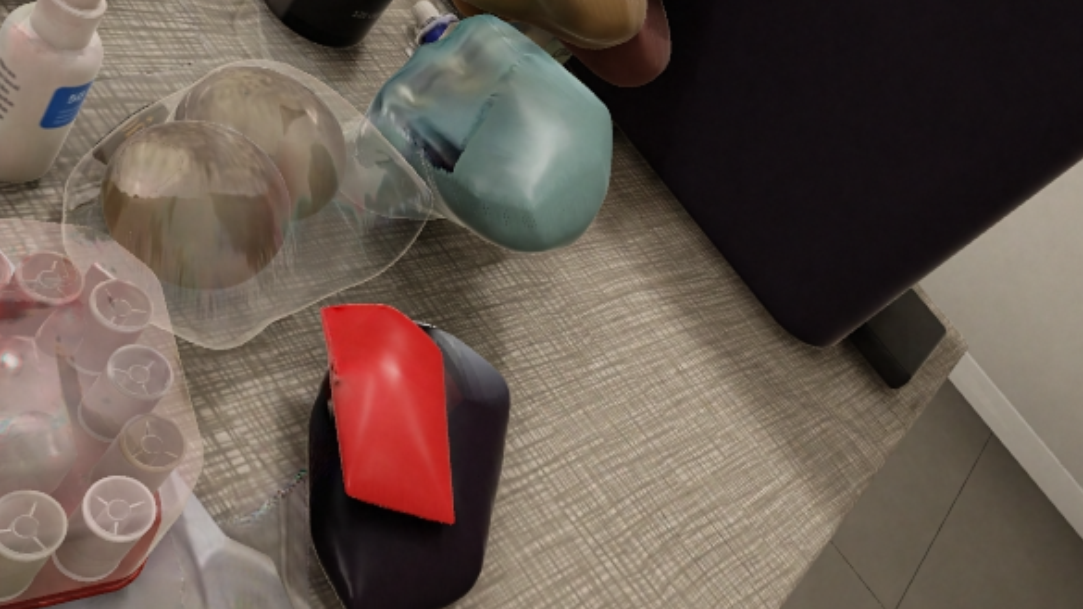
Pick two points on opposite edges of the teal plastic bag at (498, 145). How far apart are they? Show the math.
Real size ≈ 12.0 cm
Edge pixels: (406, 63), (588, 225)
Size in pixels = √((588 - 406)² + (225 - 63)²) = 244 px
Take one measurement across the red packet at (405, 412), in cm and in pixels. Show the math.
Real size ≈ 4.5 cm
Edge pixels: (335, 422), (445, 407)
Size in pixels = √((445 - 335)² + (422 - 407)²) = 111 px
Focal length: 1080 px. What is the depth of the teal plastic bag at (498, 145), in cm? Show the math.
Depth = focal length · real size / size in pixels = 1080 · 12.0 / 244 = 53.1 cm
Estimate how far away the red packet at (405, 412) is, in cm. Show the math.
Depth = focal length · real size / size in pixels = 1080 · 4.5 / 111 = 43.8 cm
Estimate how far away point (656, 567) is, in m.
0.540
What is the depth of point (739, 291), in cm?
76.1
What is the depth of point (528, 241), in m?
0.486
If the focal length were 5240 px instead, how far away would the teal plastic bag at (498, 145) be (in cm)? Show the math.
Depth = focal length · real size / size in pixels = 5240 · 12.0 / 244 = 257.7 cm
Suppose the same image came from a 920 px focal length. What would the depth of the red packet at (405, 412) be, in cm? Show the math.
Depth = focal length · real size / size in pixels = 920 · 4.5 / 111 = 37.3 cm
